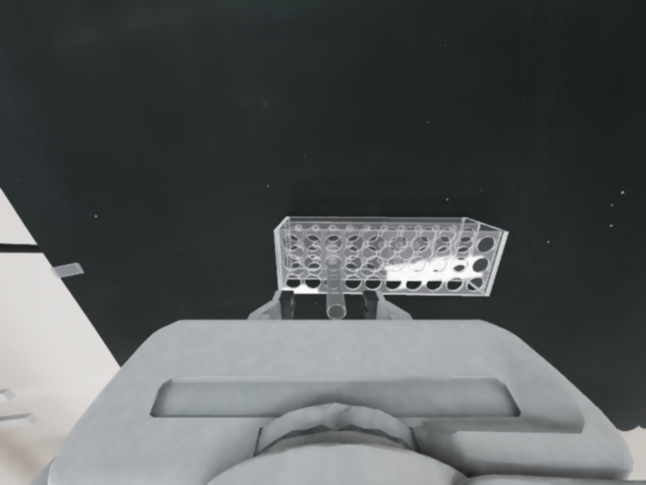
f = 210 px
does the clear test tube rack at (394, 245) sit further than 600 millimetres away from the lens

Nope.

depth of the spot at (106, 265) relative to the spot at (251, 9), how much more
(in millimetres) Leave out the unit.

106

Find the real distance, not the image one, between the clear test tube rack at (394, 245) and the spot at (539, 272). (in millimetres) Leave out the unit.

246

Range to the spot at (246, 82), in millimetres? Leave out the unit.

248

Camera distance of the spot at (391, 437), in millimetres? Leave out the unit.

64

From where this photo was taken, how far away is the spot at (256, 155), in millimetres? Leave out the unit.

274

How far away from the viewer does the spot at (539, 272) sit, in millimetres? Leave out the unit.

319

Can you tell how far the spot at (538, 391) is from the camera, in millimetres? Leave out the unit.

82

